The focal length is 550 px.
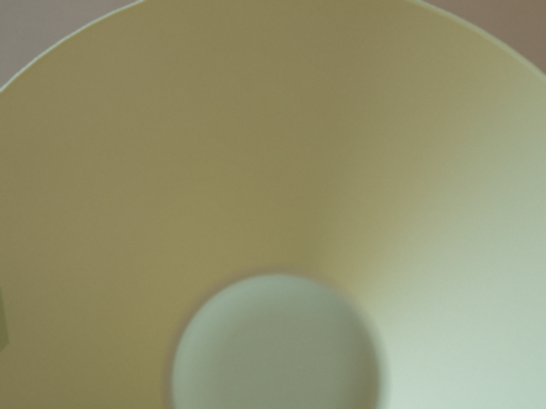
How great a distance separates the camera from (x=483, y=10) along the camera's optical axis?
179 mm

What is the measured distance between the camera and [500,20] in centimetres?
17.7

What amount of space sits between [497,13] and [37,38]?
14.8 centimetres

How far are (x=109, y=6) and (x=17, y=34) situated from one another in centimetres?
3.0

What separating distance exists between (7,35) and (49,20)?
14mm

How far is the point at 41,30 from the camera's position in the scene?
0.175 meters

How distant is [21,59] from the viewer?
0.556ft

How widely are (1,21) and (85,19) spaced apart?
0.027 m

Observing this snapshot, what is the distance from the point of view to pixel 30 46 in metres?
0.172

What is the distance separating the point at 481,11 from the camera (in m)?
0.179

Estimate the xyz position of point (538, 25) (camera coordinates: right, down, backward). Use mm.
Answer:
(86, -58, -176)

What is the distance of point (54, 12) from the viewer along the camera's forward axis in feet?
0.583

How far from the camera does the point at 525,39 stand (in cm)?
17.4

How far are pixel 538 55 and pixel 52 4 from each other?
157 millimetres

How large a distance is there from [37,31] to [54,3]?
0.012 m

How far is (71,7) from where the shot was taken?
17.9 cm

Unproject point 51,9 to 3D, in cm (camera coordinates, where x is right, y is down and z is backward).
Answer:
(-7.2, -6.4, -17.8)

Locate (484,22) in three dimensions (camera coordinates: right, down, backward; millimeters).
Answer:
(69, -59, -177)
